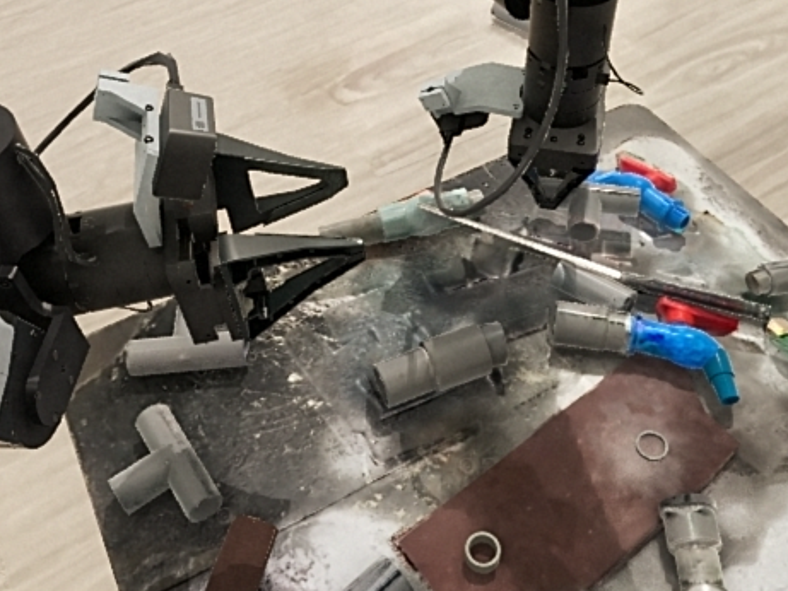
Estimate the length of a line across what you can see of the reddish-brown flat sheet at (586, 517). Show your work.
Actual size ≈ 9.6 cm
Endpoints: (526, 440), (620, 560)
Size in the image = sqrt((620 - 526)^2 + (560 - 440)^2) = 152 px
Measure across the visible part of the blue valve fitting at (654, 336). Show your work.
Actual size ≈ 12.6 cm
Endpoints: (557, 304), (731, 362)
Size in the image = sqrt((731 - 557)^2 + (362 - 304)^2) = 183 px
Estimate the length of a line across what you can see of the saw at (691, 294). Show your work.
Actual size ≈ 10.9 cm
Endpoints: (622, 278), (770, 314)
Size in the image = sqrt((770 - 622)^2 + (314 - 278)^2) = 152 px
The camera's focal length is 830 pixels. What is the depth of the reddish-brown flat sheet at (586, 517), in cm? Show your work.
Distance = focal length * actual size / size in the image = 830 * 9.6 / 152 = 52.4 cm
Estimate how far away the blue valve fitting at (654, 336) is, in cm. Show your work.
Distance = focal length * actual size / size in the image = 830 * 12.6 / 183 = 57.1 cm
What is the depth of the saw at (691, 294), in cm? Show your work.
Distance = focal length * actual size / size in the image = 830 * 10.9 / 152 = 59.5 cm
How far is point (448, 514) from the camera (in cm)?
54.0
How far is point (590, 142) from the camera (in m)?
0.592
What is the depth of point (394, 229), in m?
0.690
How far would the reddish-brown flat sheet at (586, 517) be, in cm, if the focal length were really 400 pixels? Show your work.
Distance = focal length * actual size / size in the image = 400 * 9.6 / 152 = 25.3 cm
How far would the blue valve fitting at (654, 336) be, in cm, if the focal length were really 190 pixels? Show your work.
Distance = focal length * actual size / size in the image = 190 * 12.6 / 183 = 13.1 cm
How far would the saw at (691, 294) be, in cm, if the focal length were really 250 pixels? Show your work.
Distance = focal length * actual size / size in the image = 250 * 10.9 / 152 = 17.9 cm
